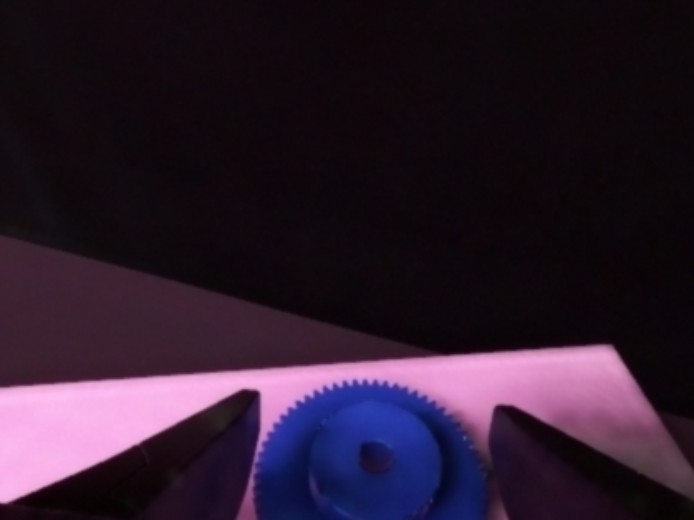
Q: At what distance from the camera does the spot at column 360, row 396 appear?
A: 5.4 inches.
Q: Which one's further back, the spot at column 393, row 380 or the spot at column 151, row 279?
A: The spot at column 151, row 279.
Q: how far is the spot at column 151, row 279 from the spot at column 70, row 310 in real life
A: 1.2 inches.
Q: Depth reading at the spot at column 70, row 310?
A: 7.1 inches.
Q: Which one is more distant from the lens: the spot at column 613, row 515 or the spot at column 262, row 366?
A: The spot at column 262, row 366.
